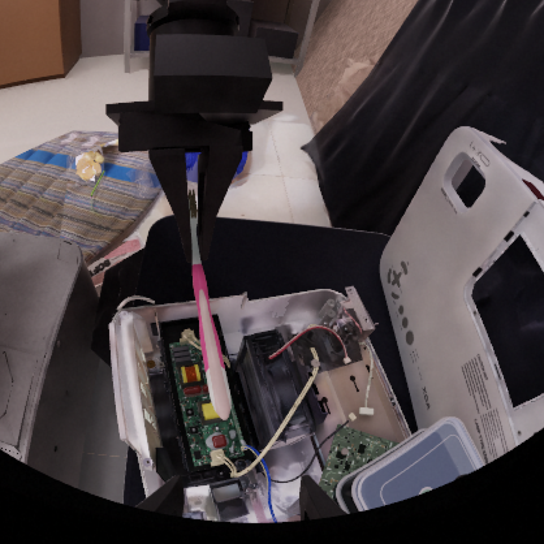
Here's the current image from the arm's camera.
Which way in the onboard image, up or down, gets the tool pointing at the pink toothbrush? Up
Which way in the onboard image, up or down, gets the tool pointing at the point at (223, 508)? Down
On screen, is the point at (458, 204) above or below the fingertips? Above
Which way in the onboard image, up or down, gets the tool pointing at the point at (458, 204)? Up
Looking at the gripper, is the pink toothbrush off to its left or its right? Left
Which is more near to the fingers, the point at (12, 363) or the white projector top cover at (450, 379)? The white projector top cover
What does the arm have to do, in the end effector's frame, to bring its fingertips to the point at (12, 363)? Left: 28.9 cm, down: 5.5 cm and forward: 19.2 cm
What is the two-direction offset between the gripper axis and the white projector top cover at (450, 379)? Right: 19.8 cm and down: 4.4 cm
